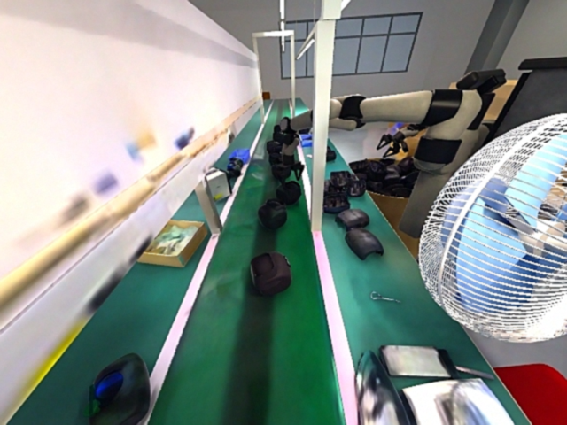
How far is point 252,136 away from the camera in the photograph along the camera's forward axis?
2112 millimetres

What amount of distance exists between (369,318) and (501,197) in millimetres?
414

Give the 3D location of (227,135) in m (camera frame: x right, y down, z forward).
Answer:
(-0.284, -0.391, 0.947)

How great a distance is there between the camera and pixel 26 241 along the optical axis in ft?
0.722

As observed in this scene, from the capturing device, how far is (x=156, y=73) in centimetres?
45.5

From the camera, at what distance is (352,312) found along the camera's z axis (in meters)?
0.525

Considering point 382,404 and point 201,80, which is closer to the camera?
point 382,404

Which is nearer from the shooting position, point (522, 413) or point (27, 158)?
point (27, 158)

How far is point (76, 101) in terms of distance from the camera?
0.915ft

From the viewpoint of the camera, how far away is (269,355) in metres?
0.457

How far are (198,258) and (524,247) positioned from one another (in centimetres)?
83.8

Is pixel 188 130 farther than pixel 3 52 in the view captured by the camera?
Yes

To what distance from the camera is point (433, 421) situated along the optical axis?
32.5cm

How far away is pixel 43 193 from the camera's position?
0.238 meters

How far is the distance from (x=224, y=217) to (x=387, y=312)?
0.741m

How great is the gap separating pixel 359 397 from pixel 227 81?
1343 millimetres

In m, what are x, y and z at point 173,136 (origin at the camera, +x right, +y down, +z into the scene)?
(-0.302, -0.207, 0.513)
